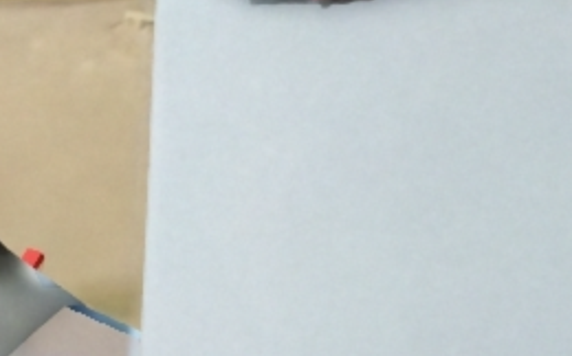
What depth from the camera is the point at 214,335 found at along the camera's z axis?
36.1cm

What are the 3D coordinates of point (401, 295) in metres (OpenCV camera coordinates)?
(0.037, 0.038, 0.364)

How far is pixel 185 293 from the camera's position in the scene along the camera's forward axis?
373 mm

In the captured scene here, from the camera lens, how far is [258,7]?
1.532 feet

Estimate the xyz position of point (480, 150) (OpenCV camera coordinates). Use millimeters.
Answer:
(67, -9, 402)

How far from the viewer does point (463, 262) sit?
37.1 cm

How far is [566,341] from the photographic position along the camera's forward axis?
348mm

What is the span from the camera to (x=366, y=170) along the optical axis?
40.1cm

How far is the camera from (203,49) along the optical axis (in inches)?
17.86

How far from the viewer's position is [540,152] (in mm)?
398

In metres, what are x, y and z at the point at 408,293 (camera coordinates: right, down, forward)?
(0.039, 0.037, 0.365)

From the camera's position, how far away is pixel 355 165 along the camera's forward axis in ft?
1.322
